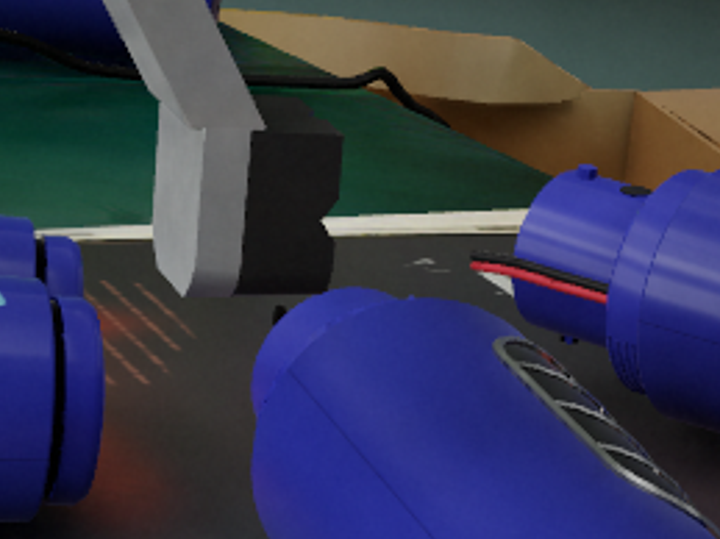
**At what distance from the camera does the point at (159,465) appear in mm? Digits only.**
430

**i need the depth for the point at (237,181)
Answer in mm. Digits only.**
292

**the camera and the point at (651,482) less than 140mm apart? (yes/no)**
No.

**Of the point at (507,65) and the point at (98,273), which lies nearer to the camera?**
point at (98,273)

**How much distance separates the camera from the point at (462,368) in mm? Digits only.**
345

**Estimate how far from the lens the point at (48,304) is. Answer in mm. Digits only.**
387

